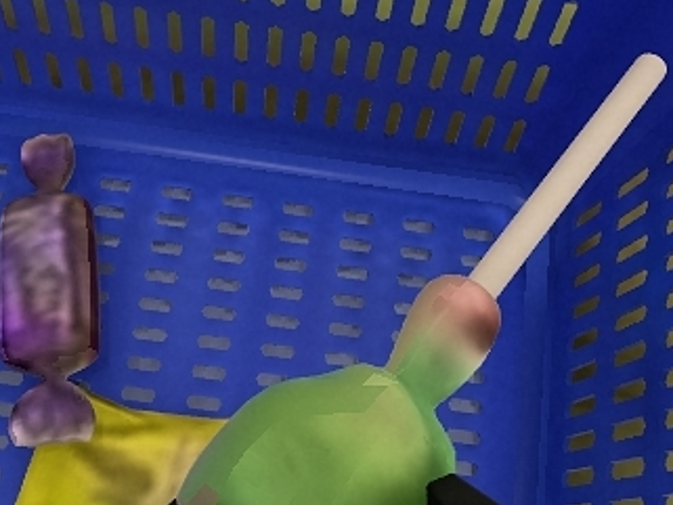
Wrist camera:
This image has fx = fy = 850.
**Question:** Tell me the distance from the viewpoint to the purple wrapped candy at (34, 256). Report lengths in cm.
**Answer:** About 19.5 cm

**Question:** From the point at (655, 191), how far is the purple wrapped candy at (34, 256)? Report lengths in cm.
**Answer:** About 13.9 cm

**Question:** Please tell me the depth of the point at (388, 216) as seen from the camera. Report lengths in cm.
**Answer:** About 22.8 cm

**Question:** Report the point-to-point distance between the point at (556, 422) and the point at (388, 216). Report lengths in cm.
**Answer:** About 6.8 cm

**Question:** Would you say the point at (355, 451) or the point at (42, 334) is farther from the camera?
**Answer:** The point at (42, 334)

**Question:** With the point at (363, 472) as zero, what's the depth of the point at (655, 191)? Report lengths in cm.
**Answer:** About 11.1 cm

**Question:** How far away does the point at (596, 348) sit from the point where this was shot? Report lengths in cm.
**Answer:** About 19.4 cm

